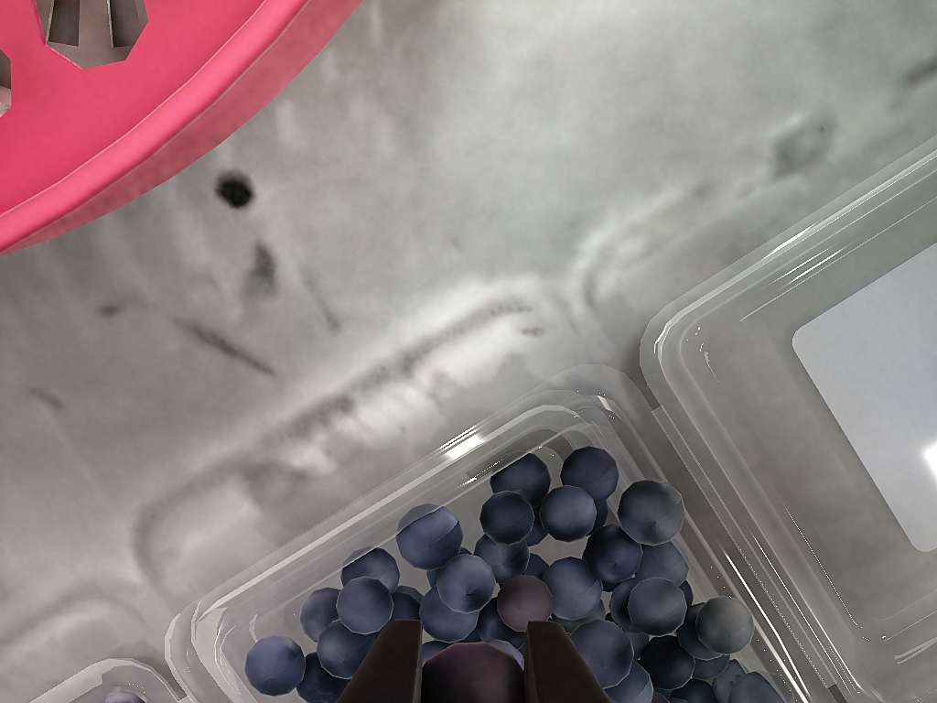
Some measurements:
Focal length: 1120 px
What would you say the width of the punnet berry at (571, 513) is? Reply in plain English. -> 1.3 centimetres, roughly.
Find the distance between the punnet berry at (571, 513) and the camera. Reply in plain English. -> That's 24.7 centimetres.
Compute the depth of the blueberry at (514, 592) in camera coordinates. Reply in plain English. -> 25.2 centimetres from the camera.
